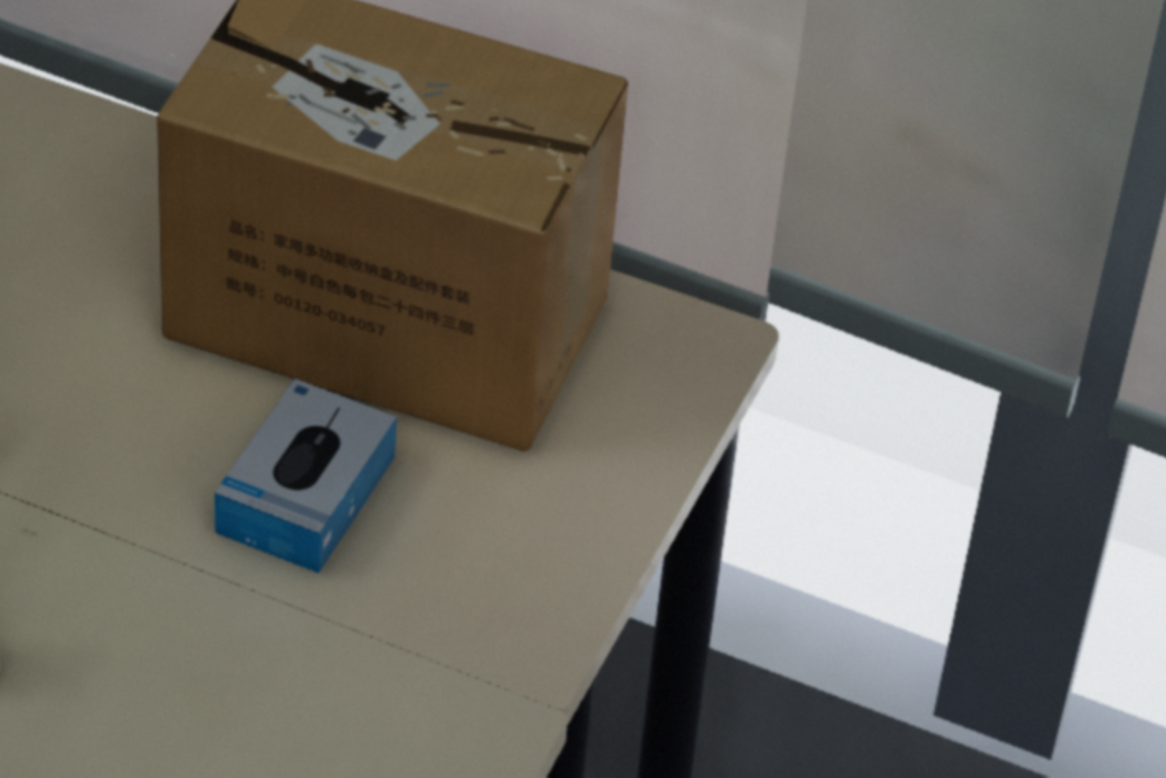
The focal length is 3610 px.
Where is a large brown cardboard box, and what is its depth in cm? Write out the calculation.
Location: (390, 245)
Opposite edges: (158, 144), (609, 274)
Apparent span = sqrt((609 - 158)^2 + (274 - 144)^2) = 469 px
Actual span ≈ 34.6 cm
Distance = focal length * actual span / apparent span = 3610 * 34.6 / 469 = 266.3 cm
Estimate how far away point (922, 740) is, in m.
3.086
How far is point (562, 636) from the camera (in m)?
2.444
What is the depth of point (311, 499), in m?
2.465
